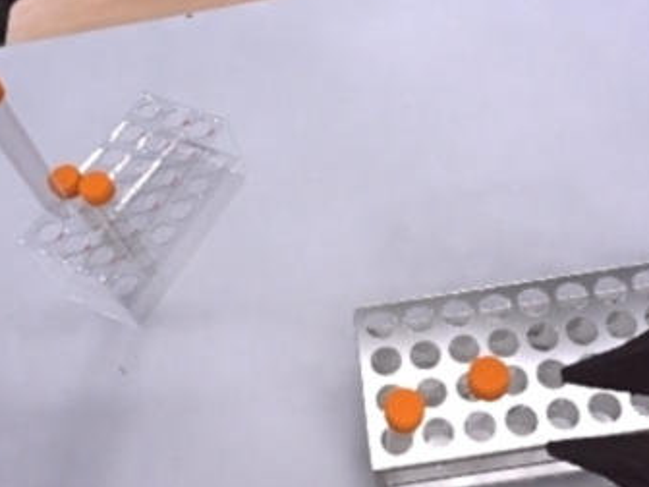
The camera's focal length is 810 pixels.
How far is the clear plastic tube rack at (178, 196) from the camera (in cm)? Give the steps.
Real size ≈ 16.7 cm
Edges: (69, 299), (200, 112)
Apparent size = sqrt((200 - 69)^2 + (299 - 112)^2) = 228 px
Distance from the camera = focal length * real size / apparent size = 810 * 16.7 / 228 = 59.3 cm
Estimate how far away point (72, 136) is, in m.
0.712
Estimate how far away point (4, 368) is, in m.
0.588
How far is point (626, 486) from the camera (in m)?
0.371
